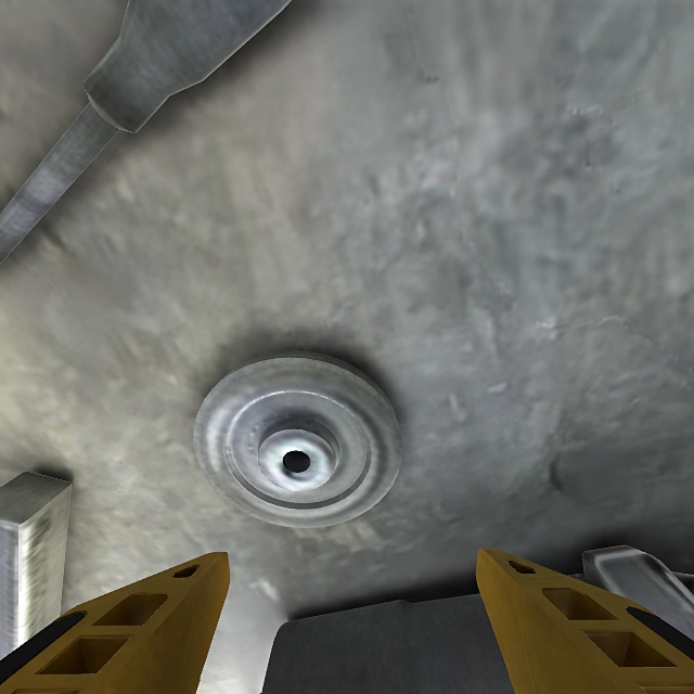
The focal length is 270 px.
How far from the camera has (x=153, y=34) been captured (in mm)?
69

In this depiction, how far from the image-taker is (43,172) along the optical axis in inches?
3.38

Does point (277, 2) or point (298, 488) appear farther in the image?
point (298, 488)

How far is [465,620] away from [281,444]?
0.143m

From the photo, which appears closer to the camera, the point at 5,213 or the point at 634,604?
the point at 634,604

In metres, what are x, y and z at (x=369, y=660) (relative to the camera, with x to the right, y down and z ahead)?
(0.012, 0.168, 0.145)

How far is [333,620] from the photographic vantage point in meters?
0.168

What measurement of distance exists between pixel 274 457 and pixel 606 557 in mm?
184

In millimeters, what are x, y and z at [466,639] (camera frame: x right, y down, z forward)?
(62, 150, 139)

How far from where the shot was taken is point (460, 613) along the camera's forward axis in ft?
0.491

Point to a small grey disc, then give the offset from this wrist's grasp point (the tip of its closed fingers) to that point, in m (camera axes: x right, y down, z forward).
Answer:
(346, 406), offset (-0.003, -0.049, 0.024)

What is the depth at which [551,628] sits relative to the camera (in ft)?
0.199

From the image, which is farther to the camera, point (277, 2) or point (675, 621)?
point (675, 621)

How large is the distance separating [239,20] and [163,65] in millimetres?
24

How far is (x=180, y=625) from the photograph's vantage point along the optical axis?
0.067 meters

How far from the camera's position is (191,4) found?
66 mm

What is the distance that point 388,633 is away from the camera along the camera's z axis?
151 millimetres

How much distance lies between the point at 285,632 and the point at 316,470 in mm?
137
